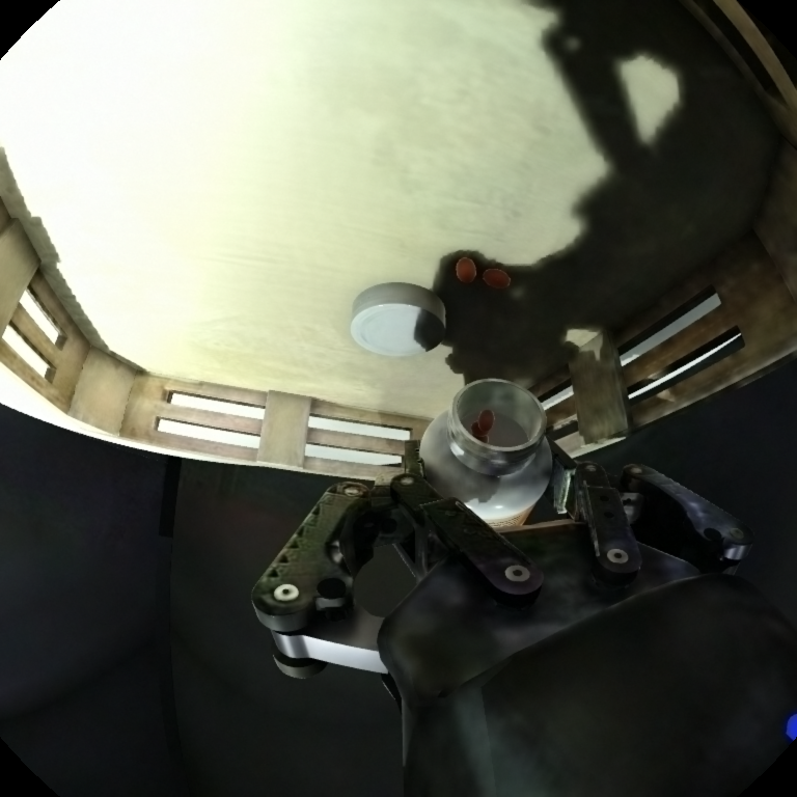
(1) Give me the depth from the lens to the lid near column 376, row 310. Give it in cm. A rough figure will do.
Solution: 13
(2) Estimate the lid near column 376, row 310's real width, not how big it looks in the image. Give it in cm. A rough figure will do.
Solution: 4
